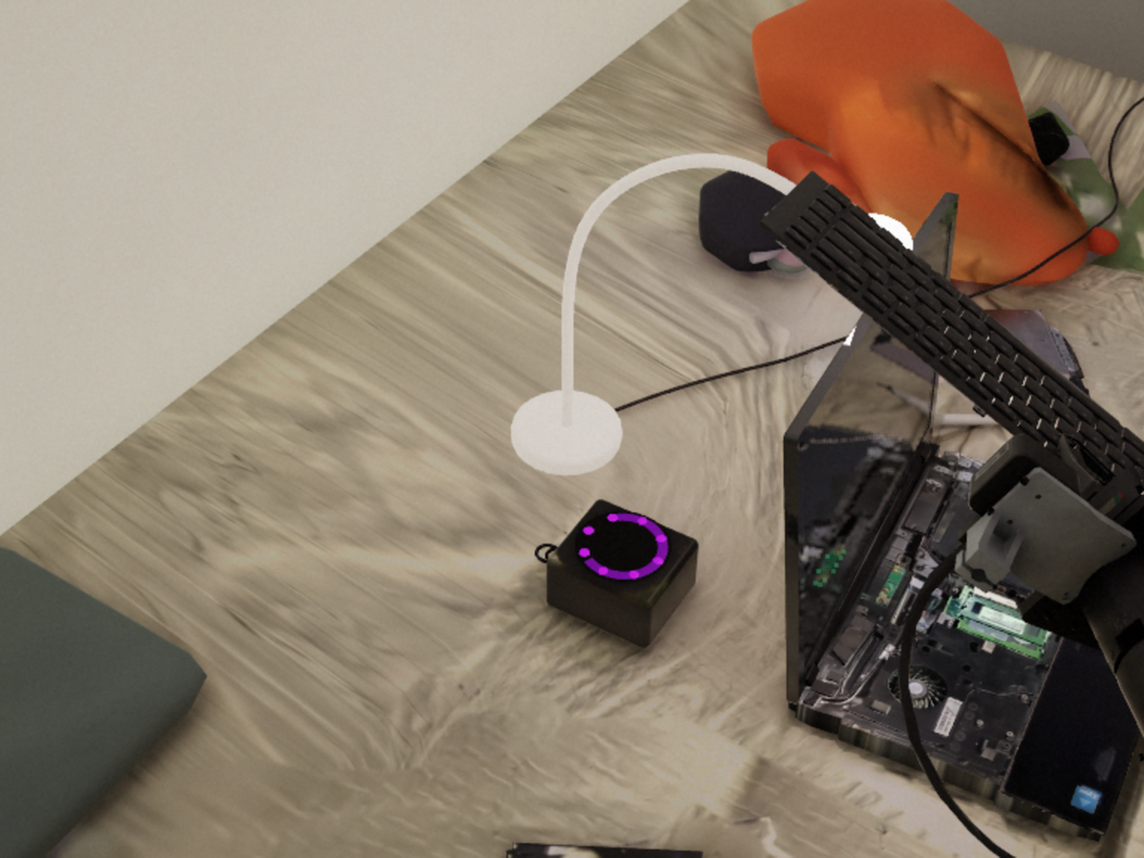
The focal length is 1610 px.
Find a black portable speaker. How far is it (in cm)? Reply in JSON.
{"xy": [630, 589], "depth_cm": 125.0}
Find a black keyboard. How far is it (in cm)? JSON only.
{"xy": [934, 328], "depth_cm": 91.5}
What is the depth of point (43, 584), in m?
1.262
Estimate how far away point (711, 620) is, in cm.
130.3
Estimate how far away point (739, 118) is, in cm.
187.0
